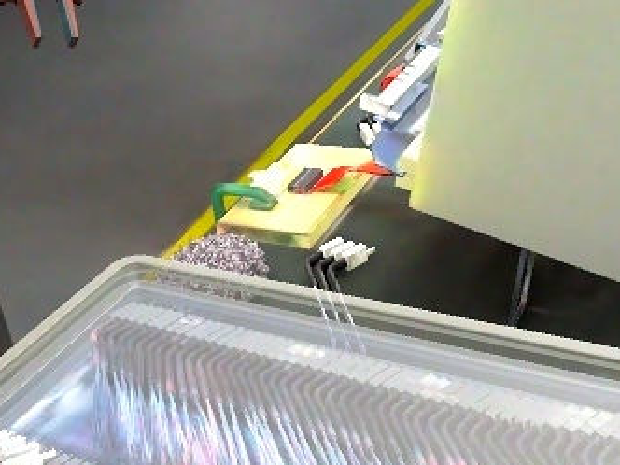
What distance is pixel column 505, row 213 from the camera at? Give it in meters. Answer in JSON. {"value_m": 0.554}
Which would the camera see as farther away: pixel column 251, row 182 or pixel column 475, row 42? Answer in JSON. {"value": "pixel column 251, row 182"}
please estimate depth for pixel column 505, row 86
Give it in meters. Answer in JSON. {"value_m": 0.518}
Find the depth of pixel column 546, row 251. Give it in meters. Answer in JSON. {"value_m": 0.554}
